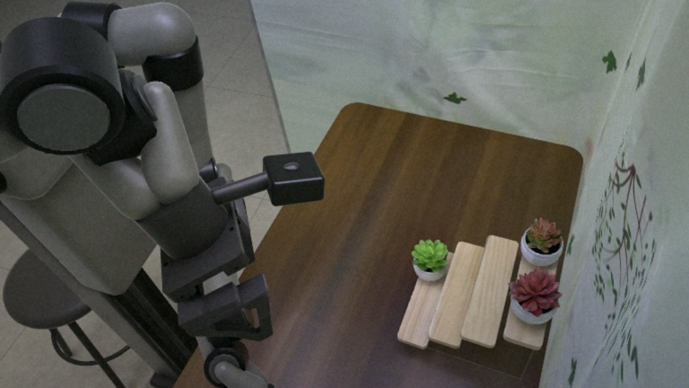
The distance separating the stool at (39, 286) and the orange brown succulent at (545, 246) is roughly 134.1 centimeters.
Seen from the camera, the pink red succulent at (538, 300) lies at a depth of 71.8 centimeters.
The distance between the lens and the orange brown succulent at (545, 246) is 77.5 centimeters.
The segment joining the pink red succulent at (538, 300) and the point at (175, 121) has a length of 55.7 centimeters.
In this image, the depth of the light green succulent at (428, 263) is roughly 93.4 centimeters.
